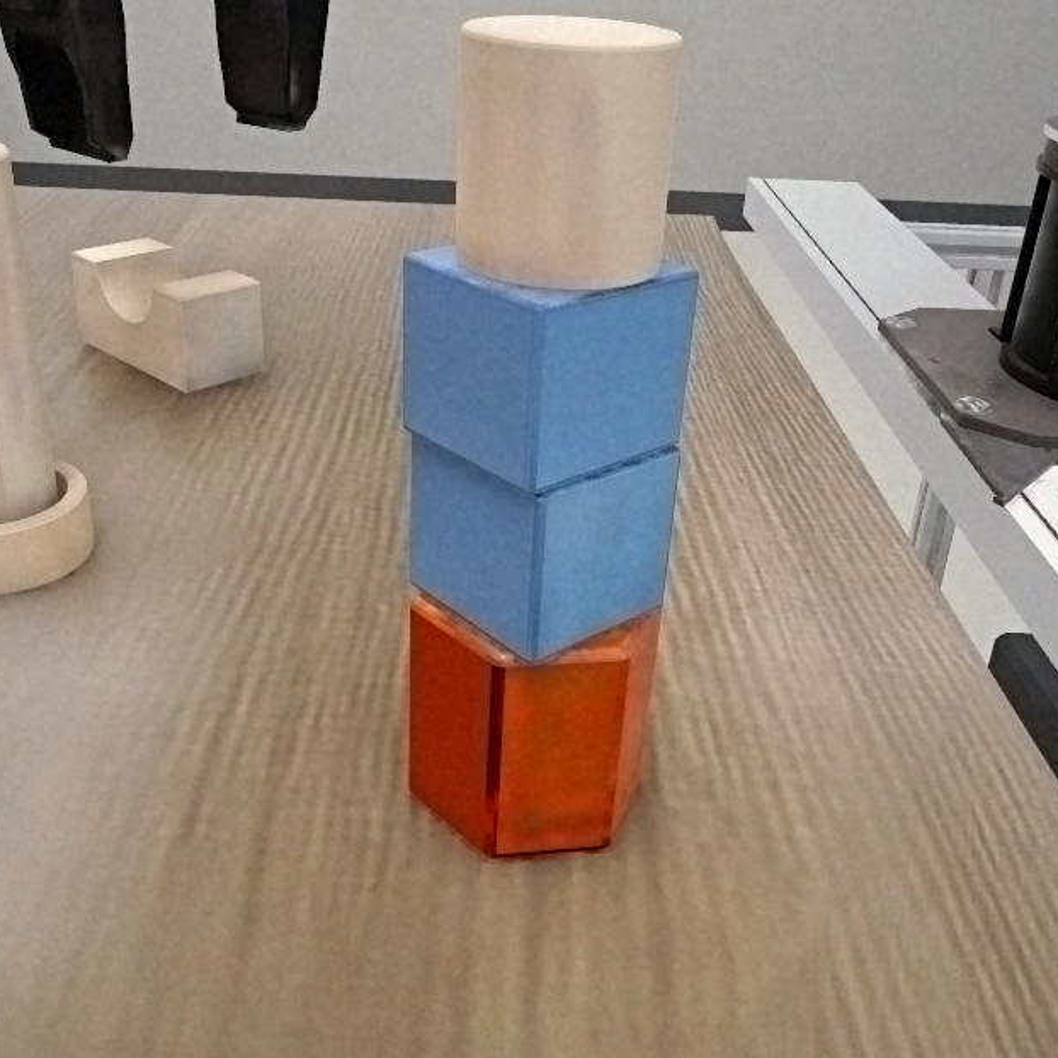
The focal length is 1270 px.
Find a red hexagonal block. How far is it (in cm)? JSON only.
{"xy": [546, 771], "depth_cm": 20.1}
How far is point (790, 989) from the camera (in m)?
0.188
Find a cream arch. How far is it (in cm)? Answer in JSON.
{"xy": [130, 288], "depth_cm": 39.8}
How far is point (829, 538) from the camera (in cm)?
31.6
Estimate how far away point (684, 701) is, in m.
0.251
